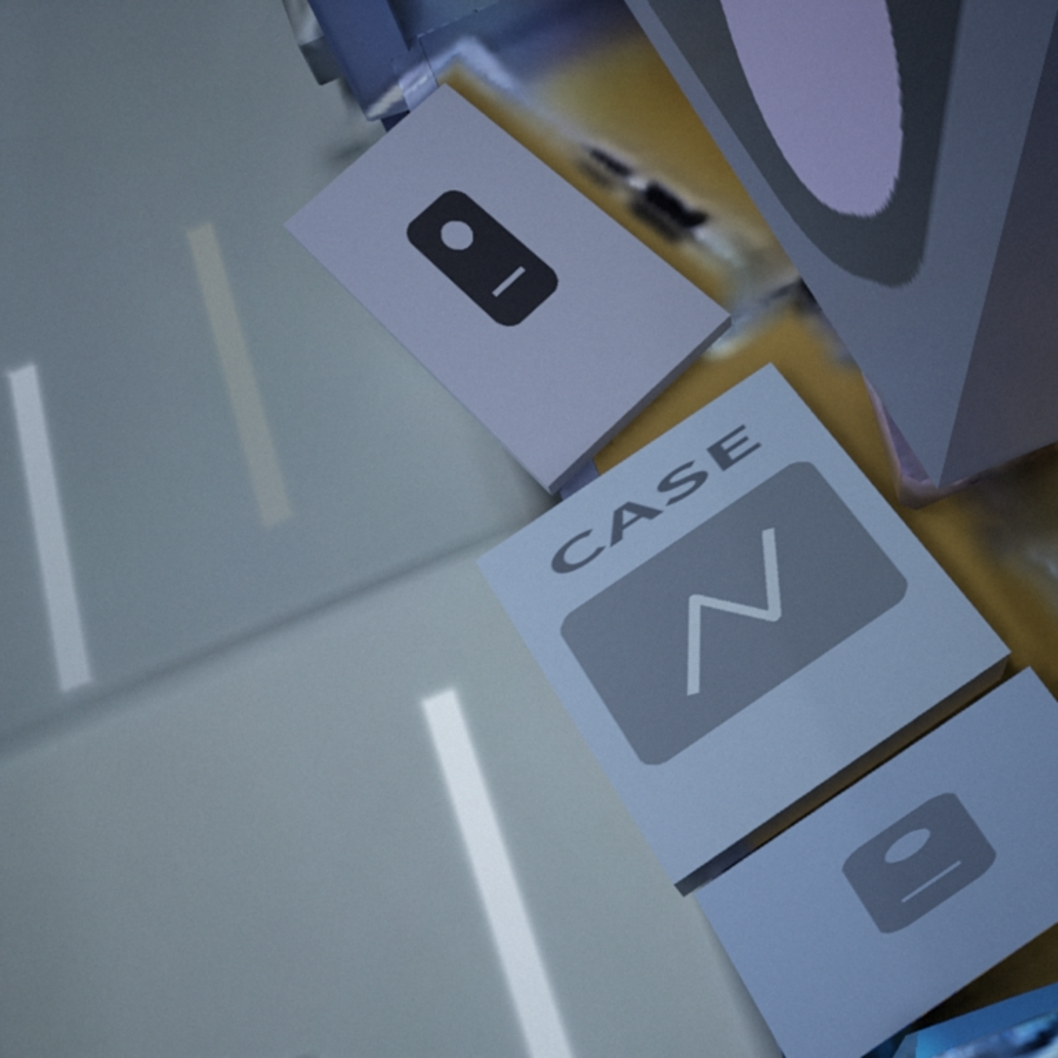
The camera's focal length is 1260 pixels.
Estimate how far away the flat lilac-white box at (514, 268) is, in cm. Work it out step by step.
Actual size ≈ 10.1 cm
Edges: (420, 363), (585, 197)
Size in the image = √((585 − 420)² + (363 − 197)²) = 234 px
Distance = focal length × actual size / size in the image = 1260 × 10.1 / 234 = 54.4 cm
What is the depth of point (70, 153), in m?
0.716
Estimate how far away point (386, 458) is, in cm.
58.6
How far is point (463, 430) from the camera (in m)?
0.583
